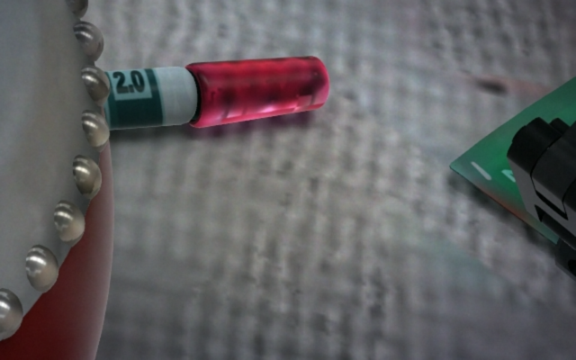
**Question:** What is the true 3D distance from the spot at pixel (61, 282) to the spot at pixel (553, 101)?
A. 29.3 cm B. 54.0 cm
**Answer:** A.

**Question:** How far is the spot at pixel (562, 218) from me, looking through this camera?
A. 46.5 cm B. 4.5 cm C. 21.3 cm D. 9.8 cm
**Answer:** A.

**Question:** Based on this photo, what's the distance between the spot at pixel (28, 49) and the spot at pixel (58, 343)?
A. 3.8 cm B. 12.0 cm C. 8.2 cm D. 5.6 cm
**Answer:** D.

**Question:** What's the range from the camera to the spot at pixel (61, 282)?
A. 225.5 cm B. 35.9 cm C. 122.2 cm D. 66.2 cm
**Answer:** B.

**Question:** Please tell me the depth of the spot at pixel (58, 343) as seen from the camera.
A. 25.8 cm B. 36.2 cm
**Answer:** B.

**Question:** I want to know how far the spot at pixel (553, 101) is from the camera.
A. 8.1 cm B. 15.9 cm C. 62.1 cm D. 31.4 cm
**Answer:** C.

